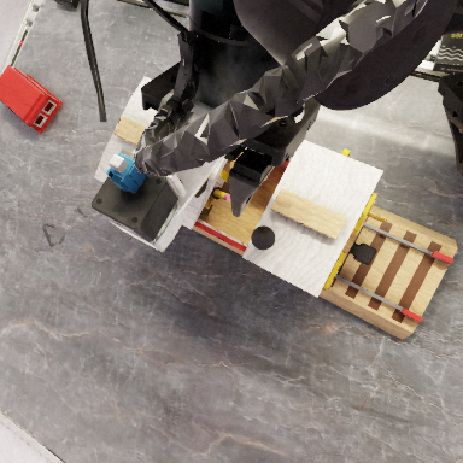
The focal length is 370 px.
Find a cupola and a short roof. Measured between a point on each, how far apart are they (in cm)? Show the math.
Cupola: at (33, 100), depth ≈ 60.2 cm
Short roof: at (306, 195), depth ≈ 32.1 cm
Gap across the image ≈ 41.5 cm
Depth gap = 60.2 − 32.1 = 28.1 cm
Total distance = √(gap across the image² + depth gap²) = √(41.5² + 28.1²) = 50.1 cm
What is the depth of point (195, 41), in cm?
19.3
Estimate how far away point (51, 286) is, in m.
0.607
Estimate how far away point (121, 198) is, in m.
0.183
